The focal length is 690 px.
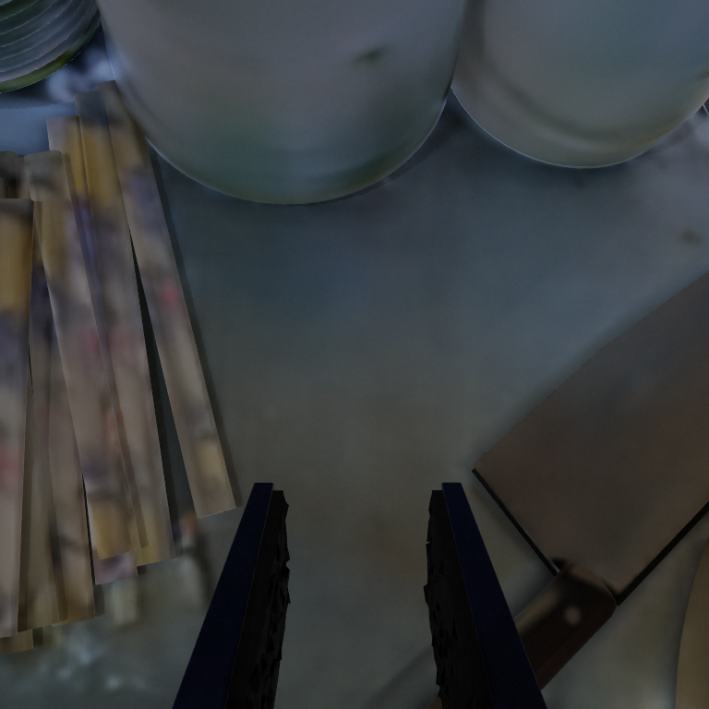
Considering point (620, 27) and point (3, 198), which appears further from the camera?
point (3, 198)

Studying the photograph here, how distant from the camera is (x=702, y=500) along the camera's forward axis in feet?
1.127

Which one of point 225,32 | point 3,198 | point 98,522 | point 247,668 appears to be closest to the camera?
point 247,668

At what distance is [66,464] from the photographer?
1.021 ft

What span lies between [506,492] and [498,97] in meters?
0.201

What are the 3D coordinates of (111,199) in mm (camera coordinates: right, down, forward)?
(-122, -77, 345)

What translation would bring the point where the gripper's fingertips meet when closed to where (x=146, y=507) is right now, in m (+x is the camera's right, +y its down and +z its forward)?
(-0.095, 0.032, 0.175)

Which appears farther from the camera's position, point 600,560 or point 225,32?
point 600,560

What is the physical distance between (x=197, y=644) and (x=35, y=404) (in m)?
0.259

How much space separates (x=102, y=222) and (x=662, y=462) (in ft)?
0.999

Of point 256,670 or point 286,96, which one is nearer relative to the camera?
point 256,670

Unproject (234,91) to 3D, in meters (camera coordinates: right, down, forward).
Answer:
(-0.049, -0.108, 0.282)

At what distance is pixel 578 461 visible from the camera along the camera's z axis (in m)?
0.344

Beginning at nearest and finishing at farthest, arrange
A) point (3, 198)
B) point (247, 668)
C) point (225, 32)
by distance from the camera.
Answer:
point (247, 668), point (225, 32), point (3, 198)

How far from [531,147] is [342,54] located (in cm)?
14.1

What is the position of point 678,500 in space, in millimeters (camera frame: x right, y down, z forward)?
(161, 73, 342)

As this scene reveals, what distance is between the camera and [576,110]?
338 millimetres

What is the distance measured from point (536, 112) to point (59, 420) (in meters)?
0.276

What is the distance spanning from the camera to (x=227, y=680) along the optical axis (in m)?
0.086

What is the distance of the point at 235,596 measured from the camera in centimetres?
10.1

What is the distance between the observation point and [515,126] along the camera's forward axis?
14.37 inches

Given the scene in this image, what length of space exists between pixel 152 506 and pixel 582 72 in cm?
27.9

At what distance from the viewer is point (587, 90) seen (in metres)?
0.326

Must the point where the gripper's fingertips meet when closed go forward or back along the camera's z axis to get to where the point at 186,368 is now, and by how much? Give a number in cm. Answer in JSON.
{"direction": "forward", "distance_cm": 19.2}

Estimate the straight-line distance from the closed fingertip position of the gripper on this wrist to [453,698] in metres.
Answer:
0.039

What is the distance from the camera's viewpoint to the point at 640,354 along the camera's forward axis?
36.3 cm

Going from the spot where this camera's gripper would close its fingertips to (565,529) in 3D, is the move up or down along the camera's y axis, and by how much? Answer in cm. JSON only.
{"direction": "down", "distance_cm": 4.7}
